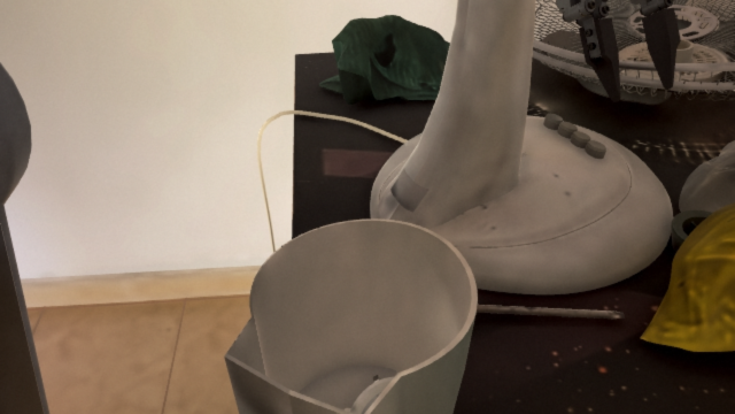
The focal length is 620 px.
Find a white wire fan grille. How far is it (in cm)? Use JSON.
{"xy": [708, 17], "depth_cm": 69.7}
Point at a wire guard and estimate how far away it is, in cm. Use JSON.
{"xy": [698, 84], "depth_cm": 52.7}
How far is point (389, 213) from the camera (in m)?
0.458
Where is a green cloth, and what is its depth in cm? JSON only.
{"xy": [419, 54], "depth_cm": 67.9}
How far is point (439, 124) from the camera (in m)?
0.436
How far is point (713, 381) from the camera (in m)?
0.374
